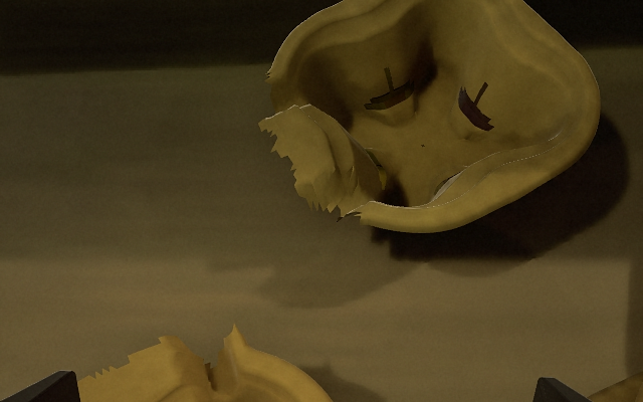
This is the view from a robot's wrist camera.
- In the image from the wrist camera, what shift lines the gripper up on the tan single cup holder near column 334, row 131?
- 0.005 meters right and 0.022 meters up
- Am I, at my fingertips, closer than 0.08 meters to the spot at column 528, row 59? Yes or no?
- No
- Looking at the gripper, is the spot at column 490, row 185 off to its left or its right?
- Right
- how far in front of the tool tip is the tan single cup holder near column 334, row 131, along the approach
- About 0.111 meters
- Can you confirm the jaws are lined up with the spot at column 454, row 183 to within 0.03 meters? Yes or no?
- No
- Still short of the spot at column 490, row 185 after the jaws advance 0.15 meters straight ahead? Yes or no?
- No
